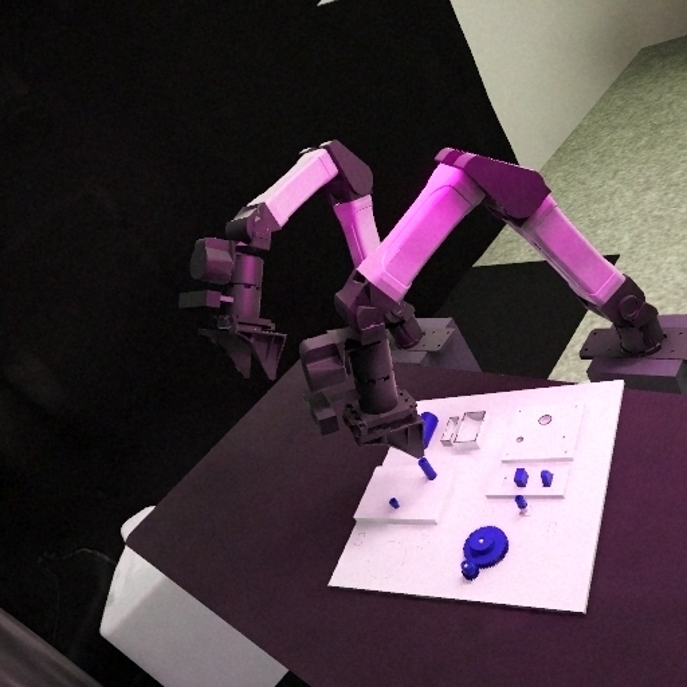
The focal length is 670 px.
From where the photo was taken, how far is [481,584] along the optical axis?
86.7 cm

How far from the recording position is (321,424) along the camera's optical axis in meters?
0.900

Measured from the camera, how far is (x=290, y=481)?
126.6 centimetres

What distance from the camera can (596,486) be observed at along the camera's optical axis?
0.892 metres

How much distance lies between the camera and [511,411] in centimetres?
108.9

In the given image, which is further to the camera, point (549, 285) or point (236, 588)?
point (549, 285)

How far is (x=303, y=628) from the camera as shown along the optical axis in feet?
3.189

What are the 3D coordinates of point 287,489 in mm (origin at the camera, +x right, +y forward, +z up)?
(-104, 1251, -272)

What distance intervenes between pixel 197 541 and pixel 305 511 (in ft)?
0.800

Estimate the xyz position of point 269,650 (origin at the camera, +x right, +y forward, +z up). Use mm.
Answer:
(-108, 975, -447)

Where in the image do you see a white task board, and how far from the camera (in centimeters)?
[475, 467], 103.4 centimeters

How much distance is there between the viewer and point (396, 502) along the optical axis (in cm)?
102.7

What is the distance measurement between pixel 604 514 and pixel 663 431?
0.151 meters

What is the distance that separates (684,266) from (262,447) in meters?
1.729

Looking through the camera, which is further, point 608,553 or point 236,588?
point 236,588

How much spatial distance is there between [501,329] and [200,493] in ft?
5.128

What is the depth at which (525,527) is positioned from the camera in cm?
89.9

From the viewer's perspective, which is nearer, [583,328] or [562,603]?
[562,603]
